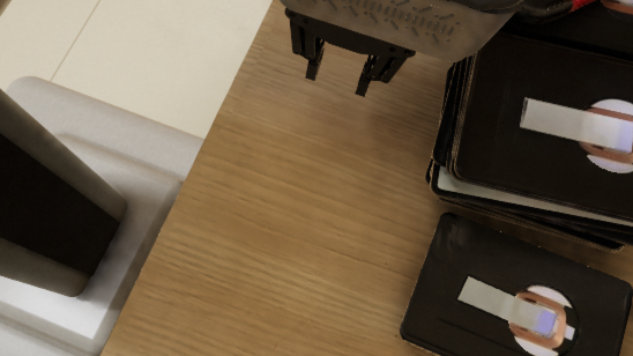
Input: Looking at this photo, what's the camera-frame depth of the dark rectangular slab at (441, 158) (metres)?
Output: around 0.369m
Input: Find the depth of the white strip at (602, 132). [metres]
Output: around 0.341m
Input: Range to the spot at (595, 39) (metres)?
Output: around 0.376m
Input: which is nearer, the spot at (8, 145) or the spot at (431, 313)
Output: the spot at (431, 313)
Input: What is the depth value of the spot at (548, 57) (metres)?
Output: around 0.359m
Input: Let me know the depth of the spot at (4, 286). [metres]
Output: around 0.847m
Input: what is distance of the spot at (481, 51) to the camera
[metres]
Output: around 0.361m
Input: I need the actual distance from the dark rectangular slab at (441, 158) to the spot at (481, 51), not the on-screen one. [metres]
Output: around 0.075m
